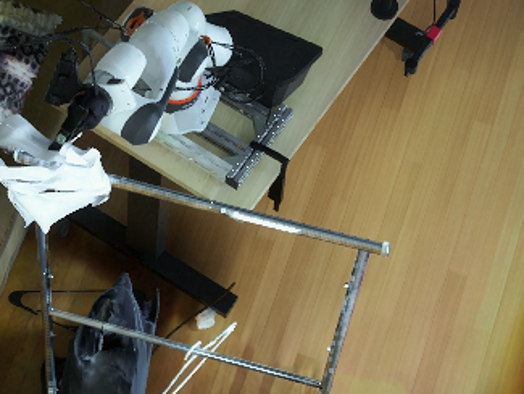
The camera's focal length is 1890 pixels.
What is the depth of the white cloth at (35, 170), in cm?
394.1
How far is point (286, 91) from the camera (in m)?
4.979
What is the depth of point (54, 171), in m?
3.799
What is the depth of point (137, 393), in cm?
497.6
